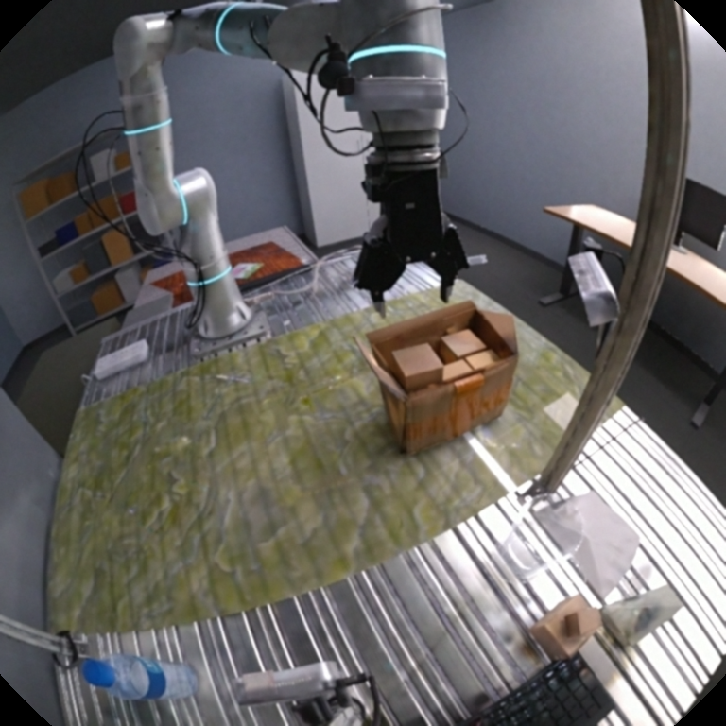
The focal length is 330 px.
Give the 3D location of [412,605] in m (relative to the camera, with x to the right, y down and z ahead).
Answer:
(0.065, 0.317, 0.347)

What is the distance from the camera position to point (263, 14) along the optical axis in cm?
25.6

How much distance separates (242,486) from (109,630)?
0.367 metres

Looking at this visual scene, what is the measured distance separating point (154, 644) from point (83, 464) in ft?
1.483

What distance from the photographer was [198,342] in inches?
32.20

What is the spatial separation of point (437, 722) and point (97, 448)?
32.39 inches

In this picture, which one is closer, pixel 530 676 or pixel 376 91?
pixel 376 91

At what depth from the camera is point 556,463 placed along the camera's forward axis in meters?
0.393

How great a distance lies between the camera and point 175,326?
3.056 feet

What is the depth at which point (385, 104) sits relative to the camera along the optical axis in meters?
0.201

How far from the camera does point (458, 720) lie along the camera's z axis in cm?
21.3

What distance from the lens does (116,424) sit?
0.625 meters

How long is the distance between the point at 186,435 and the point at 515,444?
2.069 feet

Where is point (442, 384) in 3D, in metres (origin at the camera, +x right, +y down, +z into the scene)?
(0.113, 0.030, 0.455)

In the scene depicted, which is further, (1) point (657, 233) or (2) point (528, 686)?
(2) point (528, 686)

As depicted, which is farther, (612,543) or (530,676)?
(612,543)

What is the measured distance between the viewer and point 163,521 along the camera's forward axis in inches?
17.72
